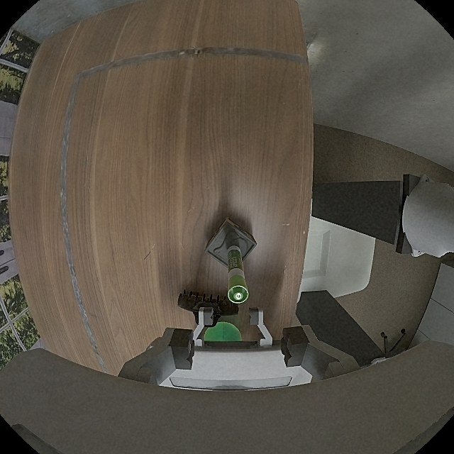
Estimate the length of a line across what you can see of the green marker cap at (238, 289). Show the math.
Physical size ~ 1.6 cm
Edges: (227, 289), (247, 289)
Size in the image = 247 - 227 = 20 px
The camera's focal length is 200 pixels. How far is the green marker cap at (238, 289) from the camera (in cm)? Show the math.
Distance from the camera = focal length * physical size / size in the image = 200 * 1.6 / 20 = 16.0 cm
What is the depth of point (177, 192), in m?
0.32
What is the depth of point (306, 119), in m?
0.29
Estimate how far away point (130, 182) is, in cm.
31.5
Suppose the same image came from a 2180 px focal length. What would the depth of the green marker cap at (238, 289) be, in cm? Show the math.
Distance from the camera = focal length * physical size / size in the image = 2180 * 1.6 / 20 = 174.4 cm
